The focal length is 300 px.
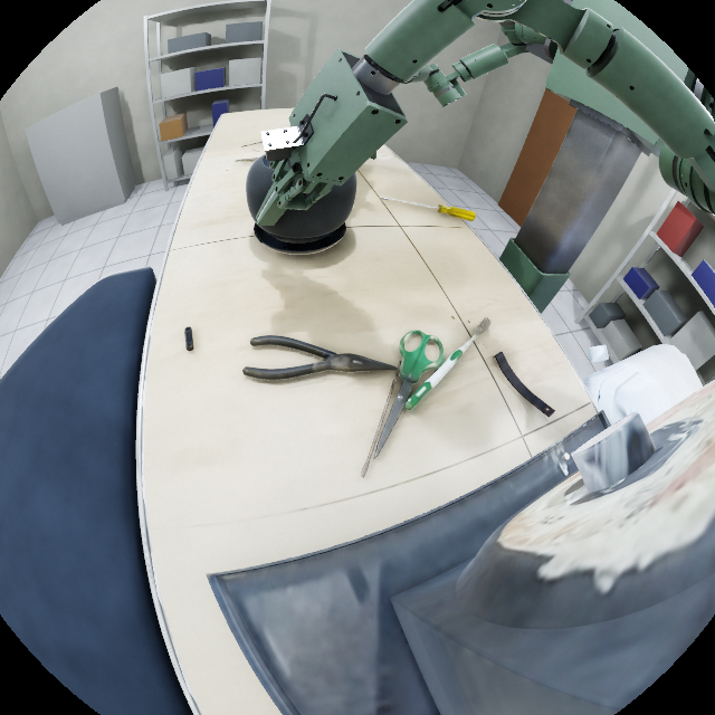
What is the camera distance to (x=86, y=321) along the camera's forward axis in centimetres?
31.9

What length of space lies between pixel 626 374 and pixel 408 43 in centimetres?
70.8

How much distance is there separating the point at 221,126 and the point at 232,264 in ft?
3.160

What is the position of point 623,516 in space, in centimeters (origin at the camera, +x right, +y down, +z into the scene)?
(9.8, 5.9, 7.0)

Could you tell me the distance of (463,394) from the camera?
13.10 inches

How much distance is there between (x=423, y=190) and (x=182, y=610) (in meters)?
0.835

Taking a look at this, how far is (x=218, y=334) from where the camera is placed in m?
0.333

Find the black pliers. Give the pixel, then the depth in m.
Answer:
[336,360], 0.324 m

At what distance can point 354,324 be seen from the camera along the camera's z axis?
0.369m

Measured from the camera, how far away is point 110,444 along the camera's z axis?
0.793 feet

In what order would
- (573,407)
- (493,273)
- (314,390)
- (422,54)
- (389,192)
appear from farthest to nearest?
(389,192)
(493,273)
(573,407)
(314,390)
(422,54)

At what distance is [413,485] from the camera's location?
26.9 cm

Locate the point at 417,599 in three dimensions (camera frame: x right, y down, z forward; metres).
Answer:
(0.038, 0.153, 0.147)

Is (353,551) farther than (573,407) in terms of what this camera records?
No

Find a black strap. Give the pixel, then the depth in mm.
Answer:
[536, 403], 325 mm

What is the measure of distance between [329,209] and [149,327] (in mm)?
280

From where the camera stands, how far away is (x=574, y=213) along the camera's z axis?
47.2 centimetres

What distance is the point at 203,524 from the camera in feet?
0.719

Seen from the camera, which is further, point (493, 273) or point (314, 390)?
point (493, 273)

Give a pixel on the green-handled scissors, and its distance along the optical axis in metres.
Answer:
(416, 359), 0.340 metres
